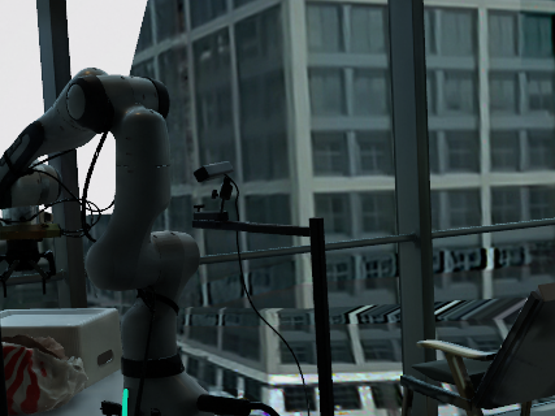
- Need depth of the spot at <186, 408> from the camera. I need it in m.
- 1.93 metres
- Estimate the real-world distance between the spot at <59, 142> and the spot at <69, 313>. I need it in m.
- 0.81 metres
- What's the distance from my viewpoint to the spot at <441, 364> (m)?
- 3.89 metres
